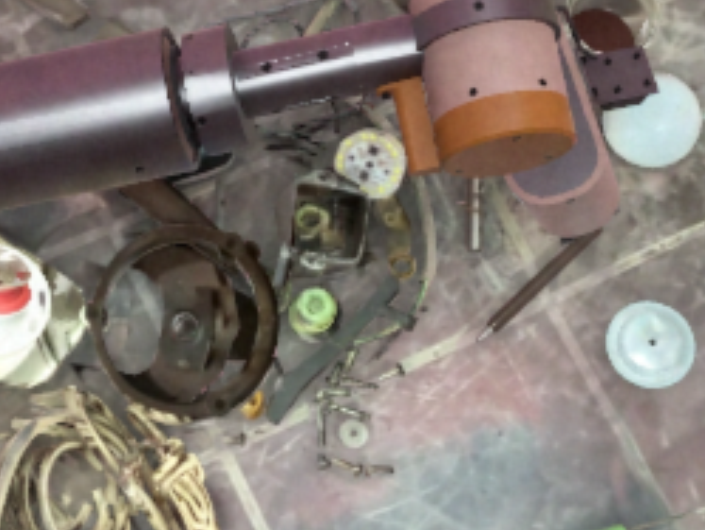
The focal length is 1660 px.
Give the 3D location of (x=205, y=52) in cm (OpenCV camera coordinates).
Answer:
(-5.8, -8.4, 64.9)

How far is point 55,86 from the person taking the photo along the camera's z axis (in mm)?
649

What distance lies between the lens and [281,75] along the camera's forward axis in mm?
655

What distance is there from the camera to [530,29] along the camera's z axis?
2.092 ft

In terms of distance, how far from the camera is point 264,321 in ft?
2.97

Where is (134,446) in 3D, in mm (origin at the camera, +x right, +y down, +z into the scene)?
(-120, 99, 910)

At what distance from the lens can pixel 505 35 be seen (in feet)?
2.08

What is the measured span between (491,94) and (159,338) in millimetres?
356

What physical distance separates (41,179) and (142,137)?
0.05 meters

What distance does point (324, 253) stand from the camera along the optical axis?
950 millimetres

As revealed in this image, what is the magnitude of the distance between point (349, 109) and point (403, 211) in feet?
0.23

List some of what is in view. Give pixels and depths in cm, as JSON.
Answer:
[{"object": "pale round disc", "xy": [658, 358], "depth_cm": 95.7}, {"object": "coiled beige cable", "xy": [97, 429], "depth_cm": 89.7}, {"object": "dark brown round housing", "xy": [179, 386], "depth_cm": 91.8}]

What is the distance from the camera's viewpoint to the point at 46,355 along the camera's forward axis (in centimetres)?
93.3

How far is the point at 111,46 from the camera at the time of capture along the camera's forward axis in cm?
65.7
